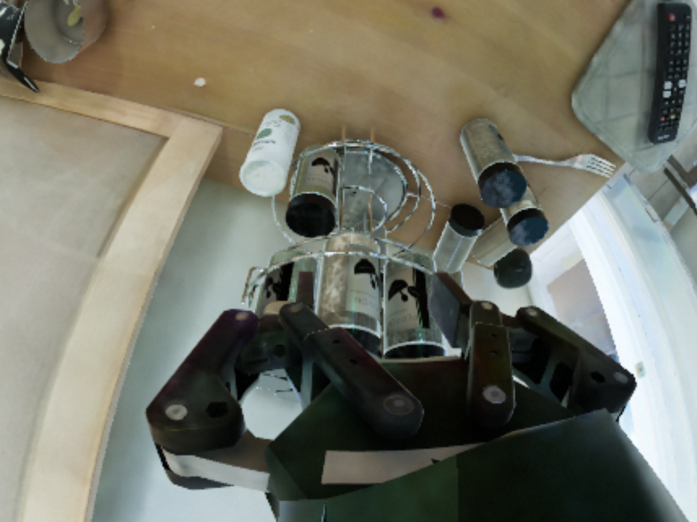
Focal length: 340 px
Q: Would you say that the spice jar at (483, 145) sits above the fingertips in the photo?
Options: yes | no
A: yes
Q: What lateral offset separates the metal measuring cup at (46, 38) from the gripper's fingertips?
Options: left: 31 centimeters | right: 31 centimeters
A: left: 31 centimeters
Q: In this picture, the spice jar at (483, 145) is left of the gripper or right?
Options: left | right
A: right
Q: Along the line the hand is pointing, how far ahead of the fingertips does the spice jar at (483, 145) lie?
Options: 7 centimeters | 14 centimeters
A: 14 centimeters
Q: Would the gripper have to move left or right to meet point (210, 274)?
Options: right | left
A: left
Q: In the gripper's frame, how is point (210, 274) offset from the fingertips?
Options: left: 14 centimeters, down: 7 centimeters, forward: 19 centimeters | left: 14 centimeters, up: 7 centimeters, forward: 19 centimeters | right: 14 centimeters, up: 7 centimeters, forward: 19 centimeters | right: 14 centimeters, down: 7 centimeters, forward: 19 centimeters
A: left: 14 centimeters, down: 7 centimeters, forward: 19 centimeters
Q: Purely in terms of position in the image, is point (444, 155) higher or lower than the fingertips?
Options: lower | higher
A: higher
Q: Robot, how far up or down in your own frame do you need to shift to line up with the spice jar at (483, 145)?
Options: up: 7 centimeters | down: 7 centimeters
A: up: 7 centimeters
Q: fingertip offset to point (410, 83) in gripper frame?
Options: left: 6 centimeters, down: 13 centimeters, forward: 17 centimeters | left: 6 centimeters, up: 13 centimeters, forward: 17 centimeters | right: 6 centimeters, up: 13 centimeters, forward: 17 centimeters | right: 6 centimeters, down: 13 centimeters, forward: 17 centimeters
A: right: 6 centimeters, up: 13 centimeters, forward: 17 centimeters
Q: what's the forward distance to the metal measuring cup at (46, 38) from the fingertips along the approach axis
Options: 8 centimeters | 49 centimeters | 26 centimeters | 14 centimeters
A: 14 centimeters
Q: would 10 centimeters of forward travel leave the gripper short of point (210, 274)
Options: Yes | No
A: Yes
